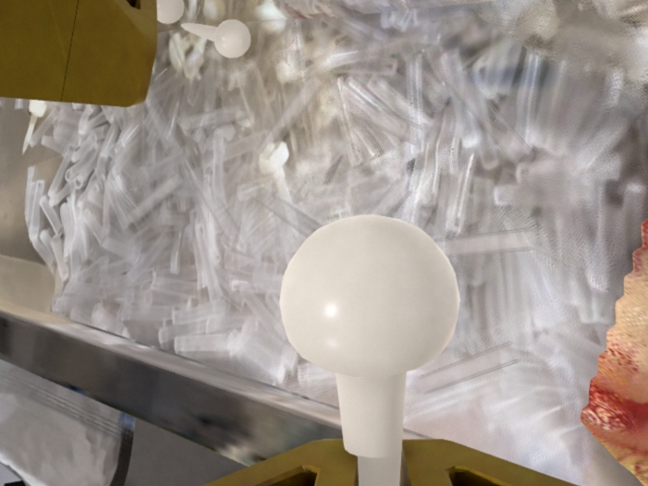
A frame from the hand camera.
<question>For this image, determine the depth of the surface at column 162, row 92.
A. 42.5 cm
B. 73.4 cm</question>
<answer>A. 42.5 cm</answer>
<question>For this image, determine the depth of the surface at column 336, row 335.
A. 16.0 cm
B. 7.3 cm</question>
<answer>B. 7.3 cm</answer>
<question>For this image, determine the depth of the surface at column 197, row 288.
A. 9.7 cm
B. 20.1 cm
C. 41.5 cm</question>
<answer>C. 41.5 cm</answer>
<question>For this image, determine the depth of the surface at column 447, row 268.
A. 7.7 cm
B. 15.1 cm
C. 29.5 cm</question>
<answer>A. 7.7 cm</answer>
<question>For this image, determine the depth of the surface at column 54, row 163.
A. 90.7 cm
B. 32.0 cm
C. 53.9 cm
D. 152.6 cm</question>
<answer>C. 53.9 cm</answer>
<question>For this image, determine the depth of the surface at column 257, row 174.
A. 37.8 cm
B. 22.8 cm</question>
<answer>A. 37.8 cm</answer>
